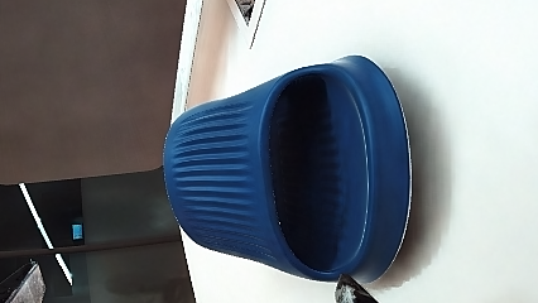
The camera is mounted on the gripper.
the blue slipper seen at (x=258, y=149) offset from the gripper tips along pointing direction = 7.7 cm
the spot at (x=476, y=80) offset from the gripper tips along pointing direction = 3.3 cm
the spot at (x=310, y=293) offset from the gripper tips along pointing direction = 10.3 cm
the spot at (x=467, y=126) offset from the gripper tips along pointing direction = 3.2 cm
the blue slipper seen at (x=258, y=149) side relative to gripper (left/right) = right
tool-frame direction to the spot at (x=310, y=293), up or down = down
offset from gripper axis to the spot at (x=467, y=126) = right by 9.8 cm; up by 3.7 cm
